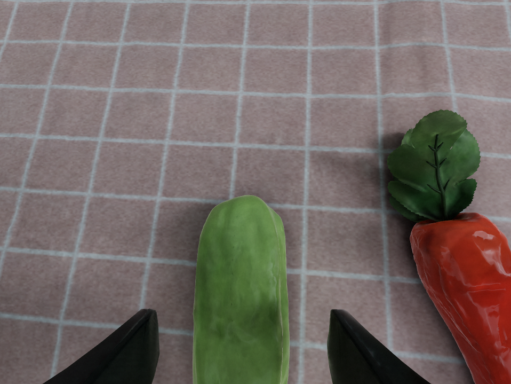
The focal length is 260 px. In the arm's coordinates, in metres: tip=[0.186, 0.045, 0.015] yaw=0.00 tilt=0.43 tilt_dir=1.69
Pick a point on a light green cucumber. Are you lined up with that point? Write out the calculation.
Light green cucumber: pixel (249, 313)
Going straight down, the gripper lands at: (244, 324)
Offset right in the image ≈ 0.002 m
Offset up in the image ≈ 0.004 m
Image right, in the arm's axes = (cos(yaw), sin(yaw)) = (cos(0.00), sin(0.00)) = (1.000, 0.000)
Image up, in the arm's axes = (-sin(yaw), cos(yaw)) = (0.000, 1.000)
Move = offset right × image right + offset up × image up = 0.002 × (1.000, 0.000) + 0.004 × (0.000, 1.000) = (0.002, 0.004) m
New position = tip + move = (0.186, 0.045) + (0.002, 0.004) = (0.188, 0.049) m
Length of the move = √(0.002² + 0.004²) = 0.004 m
Lined up (within 0.02 m)? 0.004 < 0.02, so yes
